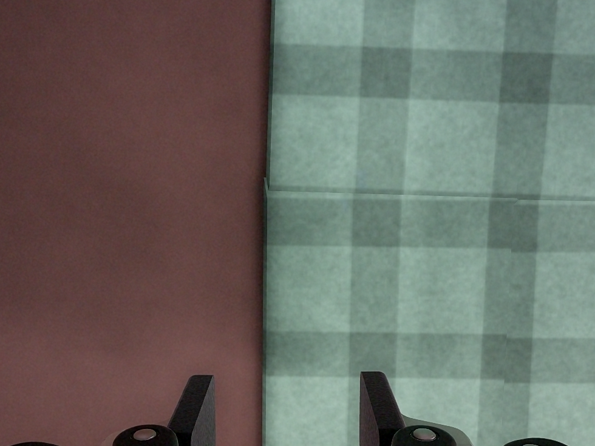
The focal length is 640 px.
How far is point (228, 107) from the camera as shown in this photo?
0.624ft

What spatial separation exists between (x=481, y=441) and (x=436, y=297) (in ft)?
0.16

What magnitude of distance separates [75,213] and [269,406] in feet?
0.27

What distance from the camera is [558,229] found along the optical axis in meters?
0.19

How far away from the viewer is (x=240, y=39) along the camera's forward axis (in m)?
0.19

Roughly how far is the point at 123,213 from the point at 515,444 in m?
0.13

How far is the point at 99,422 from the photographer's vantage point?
20.3 centimetres

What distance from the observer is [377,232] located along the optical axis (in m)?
0.19

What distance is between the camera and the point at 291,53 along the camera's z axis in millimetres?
183

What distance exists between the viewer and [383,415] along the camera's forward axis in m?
0.14

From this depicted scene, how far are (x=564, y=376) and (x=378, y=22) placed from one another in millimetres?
119

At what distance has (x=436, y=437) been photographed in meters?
0.12

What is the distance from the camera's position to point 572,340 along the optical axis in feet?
0.63

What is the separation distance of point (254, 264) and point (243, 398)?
1.69 inches

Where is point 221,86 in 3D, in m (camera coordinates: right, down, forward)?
(-0.022, -0.040, 0.189)

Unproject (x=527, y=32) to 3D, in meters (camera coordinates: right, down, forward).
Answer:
(0.065, -0.054, 0.182)

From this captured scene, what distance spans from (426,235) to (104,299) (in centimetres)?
10.0

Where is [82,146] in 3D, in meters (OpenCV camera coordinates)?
(-0.064, -0.023, 0.192)
